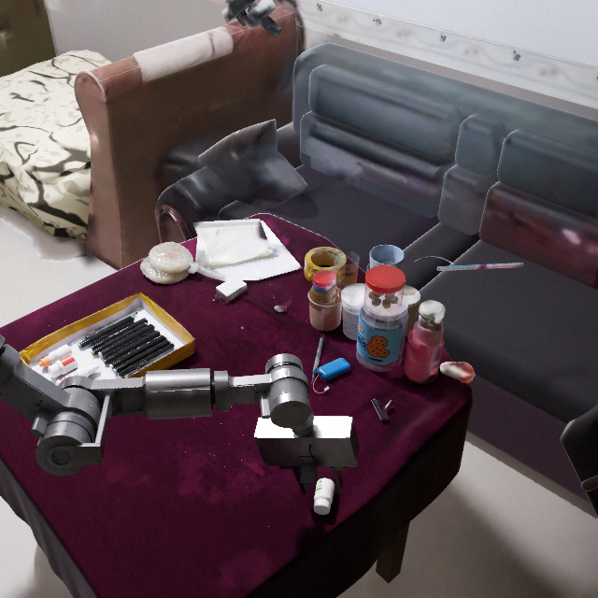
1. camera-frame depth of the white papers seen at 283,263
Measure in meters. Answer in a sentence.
The z-distance from the camera to the white papers seen at 283,263 is 1.89m.
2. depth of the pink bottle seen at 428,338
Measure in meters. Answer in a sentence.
The z-distance from the camera to the pink bottle seen at 428,338 is 1.47m.
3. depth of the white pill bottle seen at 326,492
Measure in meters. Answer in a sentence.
The z-distance from the camera to the white pill bottle seen at 326,492 is 1.29m.
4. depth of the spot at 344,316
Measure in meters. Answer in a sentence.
The z-distance from the camera to the spot at 344,316 is 1.64m.
